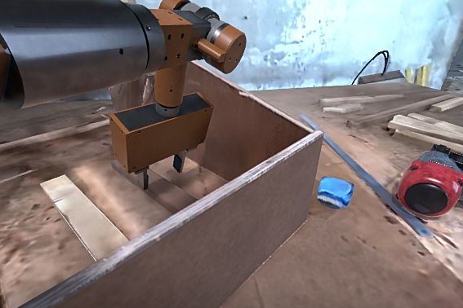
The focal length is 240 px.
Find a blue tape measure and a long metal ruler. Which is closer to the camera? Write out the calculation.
Blue tape measure: pixel (339, 191), depth: about 47.4 cm
Long metal ruler: pixel (360, 171), depth: about 59.0 cm
Compare the depths: 47.4 < 59.0
Closer to the camera: blue tape measure
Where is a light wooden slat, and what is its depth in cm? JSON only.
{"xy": [108, 239], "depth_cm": 39.0}
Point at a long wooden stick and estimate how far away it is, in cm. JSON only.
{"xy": [372, 119], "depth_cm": 83.6}
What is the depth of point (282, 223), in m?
0.374
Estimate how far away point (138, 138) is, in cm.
34.2
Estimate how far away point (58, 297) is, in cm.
15.1
